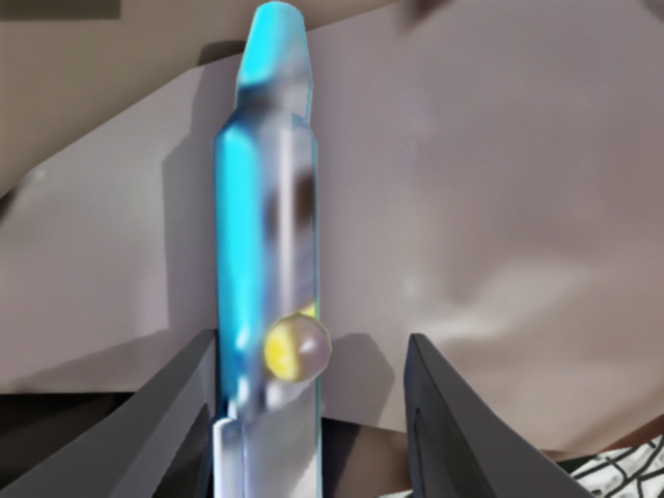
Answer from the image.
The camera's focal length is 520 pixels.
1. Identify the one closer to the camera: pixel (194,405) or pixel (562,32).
pixel (194,405)
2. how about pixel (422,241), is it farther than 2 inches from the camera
yes
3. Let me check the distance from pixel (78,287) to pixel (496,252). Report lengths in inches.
~3.8 inches
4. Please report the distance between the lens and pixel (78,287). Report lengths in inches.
~4.7 inches
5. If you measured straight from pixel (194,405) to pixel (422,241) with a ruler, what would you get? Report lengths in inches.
~2.4 inches
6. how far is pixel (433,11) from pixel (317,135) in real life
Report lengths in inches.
~1.5 inches
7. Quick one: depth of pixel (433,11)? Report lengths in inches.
~4.7 inches
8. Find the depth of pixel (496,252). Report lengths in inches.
~4.7 inches
